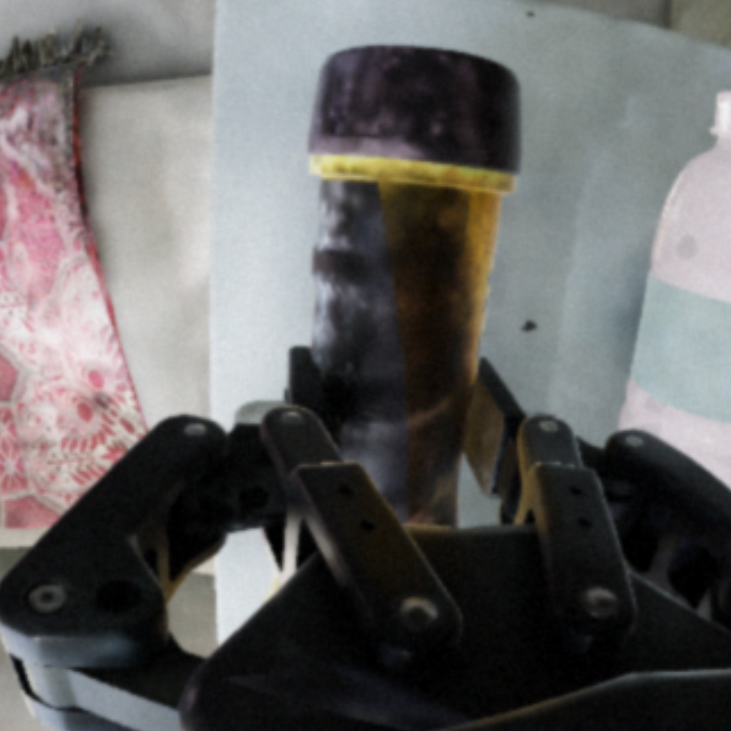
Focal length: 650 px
[INFO] greater camera distance (the surface at [611, 103], the surface at [527, 670]): The surface at [611, 103].
[INFO] less depth (the surface at [593, 274] vs the surface at [313, 5]): The surface at [313, 5].
[INFO] depth to the surface at [146, 620]: 3.0 inches.
[INFO] the surface at [611, 103] / the surface at [313, 5] distance: 4.1 inches.
[INFO] depth to the surface at [438, 329]: 5.6 inches.
[INFO] the surface at [438, 329]–the surface at [527, 670] distance: 3.2 inches.
[INFO] camera range to the surface at [654, 575]: 4.8 inches.
